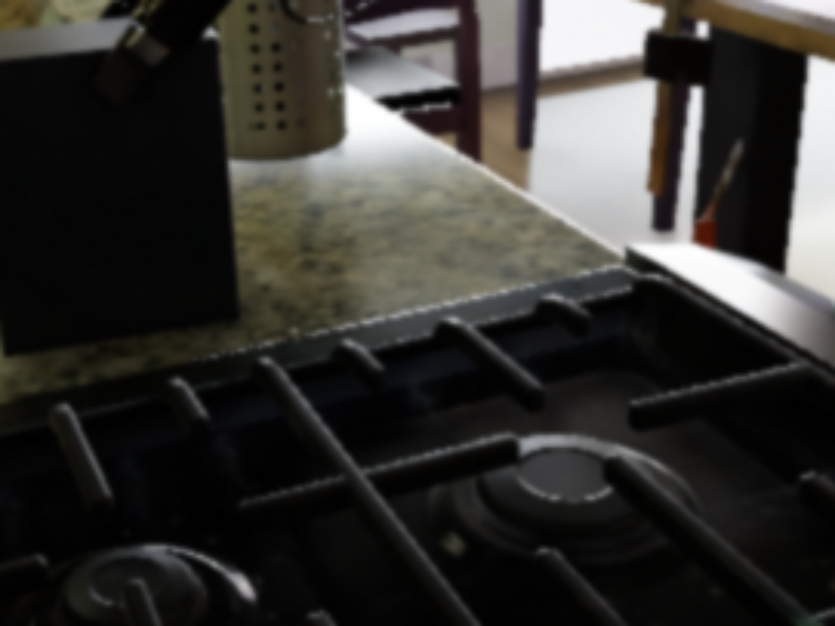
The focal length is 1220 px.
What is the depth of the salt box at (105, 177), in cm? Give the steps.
Real size ≈ 17.3 cm
Opposite edges: (80, 22), (131, 335)
Size in the image = √((131 - 80)² + (335 - 22)²) = 317 px
Distance from the camera = focal length × real size / size in the image = 1220 × 17.3 / 317 = 66.6 cm
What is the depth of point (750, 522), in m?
0.527
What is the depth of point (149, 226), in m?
0.662
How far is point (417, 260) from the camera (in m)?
0.754
